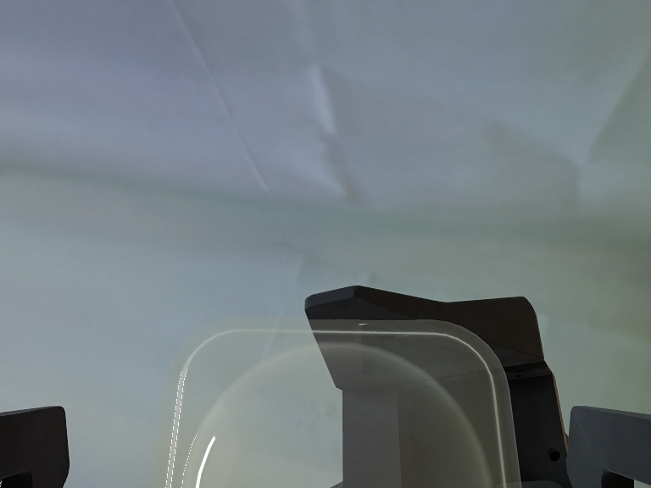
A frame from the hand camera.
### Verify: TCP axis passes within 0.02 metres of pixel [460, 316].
no

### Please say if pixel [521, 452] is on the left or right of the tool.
right

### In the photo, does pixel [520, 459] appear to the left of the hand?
no

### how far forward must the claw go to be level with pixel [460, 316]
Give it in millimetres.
40 millimetres

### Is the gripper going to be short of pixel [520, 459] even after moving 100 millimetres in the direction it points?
no

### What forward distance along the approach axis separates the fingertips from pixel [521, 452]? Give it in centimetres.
6.6 centimetres

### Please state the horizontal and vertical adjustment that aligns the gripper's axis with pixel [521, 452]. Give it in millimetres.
right: 64 millimetres and down: 41 millimetres

